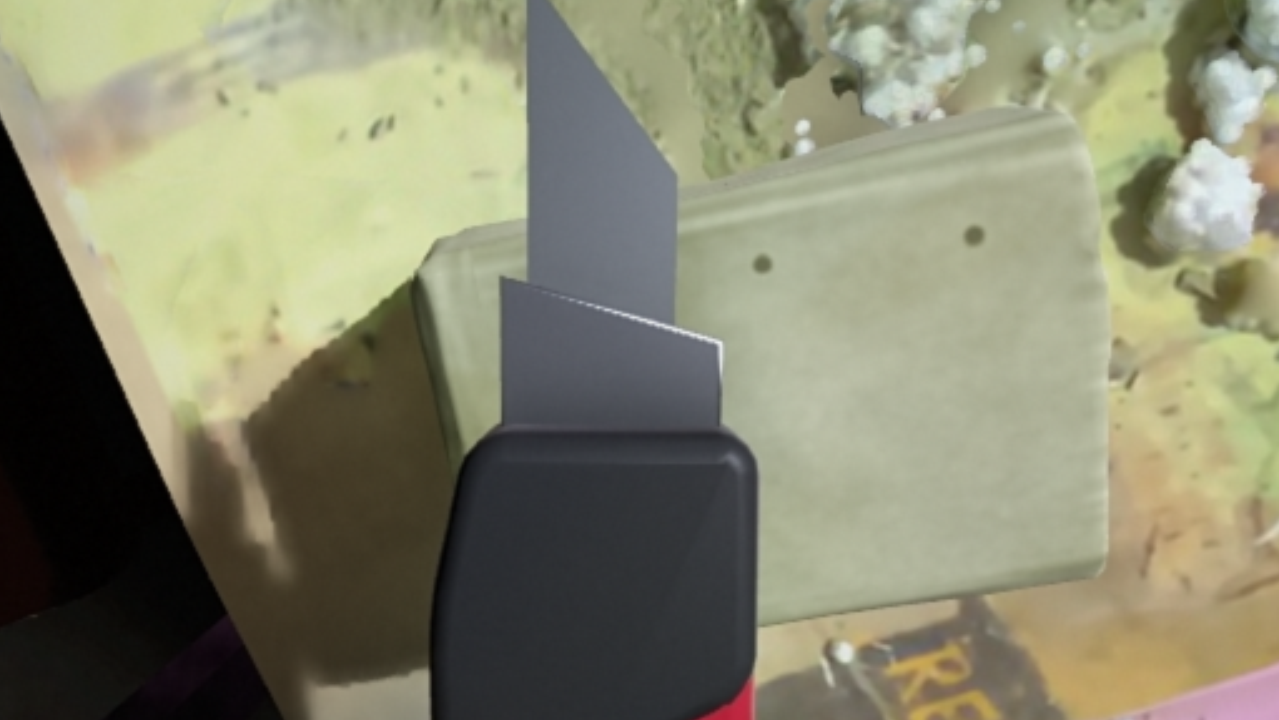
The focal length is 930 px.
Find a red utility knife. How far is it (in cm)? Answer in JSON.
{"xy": [542, 691], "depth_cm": 8.6}
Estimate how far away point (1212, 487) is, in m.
0.21
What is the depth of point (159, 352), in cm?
21.3
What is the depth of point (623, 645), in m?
0.09
